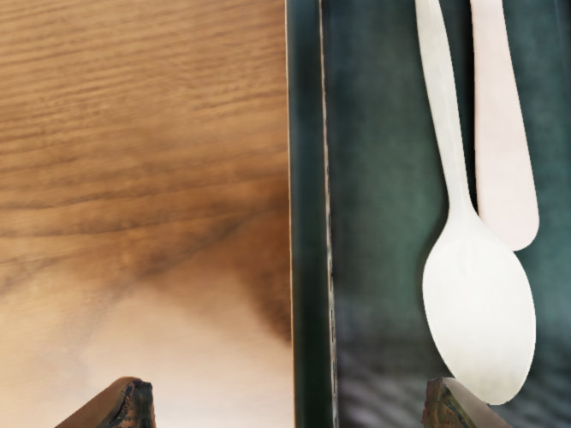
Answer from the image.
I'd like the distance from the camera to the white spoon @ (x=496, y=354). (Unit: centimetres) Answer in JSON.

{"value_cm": 18.1}

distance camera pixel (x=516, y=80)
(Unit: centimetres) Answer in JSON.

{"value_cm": 21.0}

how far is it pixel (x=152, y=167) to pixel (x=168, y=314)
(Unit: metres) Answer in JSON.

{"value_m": 0.058}

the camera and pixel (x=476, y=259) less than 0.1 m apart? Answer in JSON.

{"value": false}

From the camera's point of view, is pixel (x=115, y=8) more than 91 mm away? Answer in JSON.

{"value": true}

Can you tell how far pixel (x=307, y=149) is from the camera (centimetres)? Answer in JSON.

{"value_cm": 11.7}

